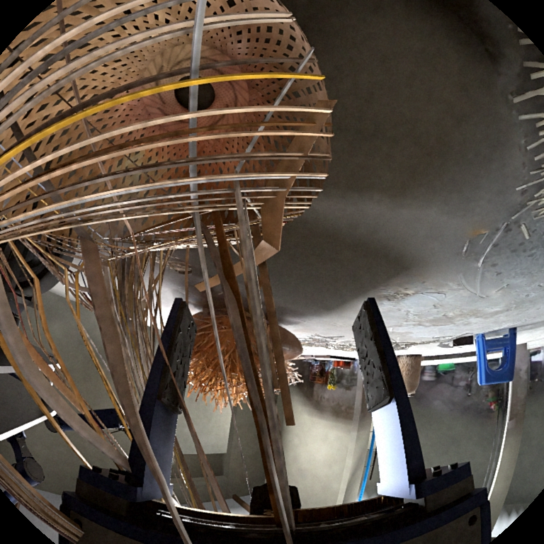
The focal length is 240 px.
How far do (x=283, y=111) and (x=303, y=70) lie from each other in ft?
0.194

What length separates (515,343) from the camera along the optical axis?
786mm

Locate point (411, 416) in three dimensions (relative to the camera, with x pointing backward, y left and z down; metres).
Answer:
(-0.069, -0.053, 0.055)

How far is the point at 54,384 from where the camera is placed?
62 mm

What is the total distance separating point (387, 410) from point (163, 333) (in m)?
0.102

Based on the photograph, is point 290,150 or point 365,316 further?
point 365,316

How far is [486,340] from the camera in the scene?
0.926 metres

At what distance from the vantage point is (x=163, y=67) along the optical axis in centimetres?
13.2

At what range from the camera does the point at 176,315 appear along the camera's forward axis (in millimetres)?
105

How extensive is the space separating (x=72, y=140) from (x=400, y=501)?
322 mm

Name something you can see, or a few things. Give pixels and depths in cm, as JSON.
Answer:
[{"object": "blue plastic stool", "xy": [495, 346], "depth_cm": 87.7}]

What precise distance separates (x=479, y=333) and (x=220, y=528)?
153.9 cm

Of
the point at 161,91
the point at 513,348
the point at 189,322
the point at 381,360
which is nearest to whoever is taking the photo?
the point at 161,91

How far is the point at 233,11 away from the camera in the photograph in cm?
7.5

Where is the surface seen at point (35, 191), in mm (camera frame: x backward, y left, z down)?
(-113, 184, -63)

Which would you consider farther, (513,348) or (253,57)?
(513,348)

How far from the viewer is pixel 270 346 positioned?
0.113m

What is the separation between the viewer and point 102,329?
49 mm
